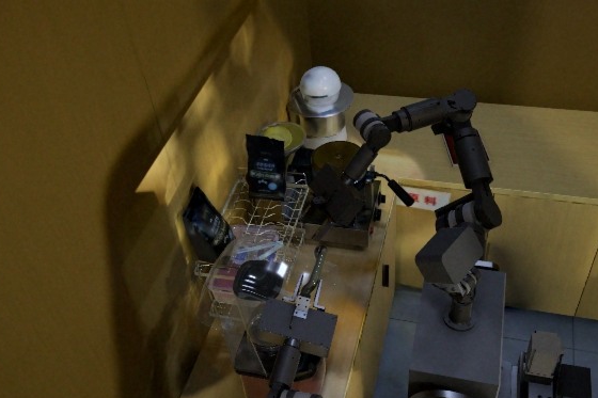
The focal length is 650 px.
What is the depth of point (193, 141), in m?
1.751
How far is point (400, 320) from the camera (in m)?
2.840
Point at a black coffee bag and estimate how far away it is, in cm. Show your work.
Location: (258, 181)
Edges: (247, 167), (286, 168)
Size in the image = √((286 - 247)² + (168 - 167)²) = 39 px
True size ≈ 11.9 cm
Depth = focal length · true size / size in the image = 650 · 11.9 / 39 = 198.3 cm
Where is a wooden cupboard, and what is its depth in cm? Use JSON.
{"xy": [374, 335], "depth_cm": 233.0}
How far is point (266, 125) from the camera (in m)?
2.336
